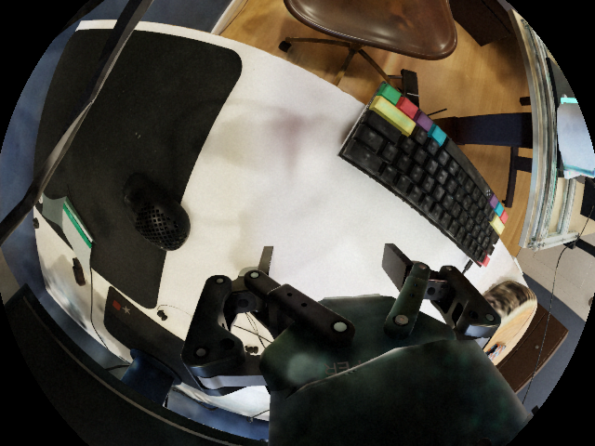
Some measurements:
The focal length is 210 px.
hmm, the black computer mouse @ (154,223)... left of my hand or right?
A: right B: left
B: left
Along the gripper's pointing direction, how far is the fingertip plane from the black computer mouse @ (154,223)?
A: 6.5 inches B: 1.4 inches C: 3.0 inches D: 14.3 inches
B: 1.4 inches
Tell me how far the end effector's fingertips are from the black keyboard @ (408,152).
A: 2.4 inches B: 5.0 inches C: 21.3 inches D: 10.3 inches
B: 5.0 inches
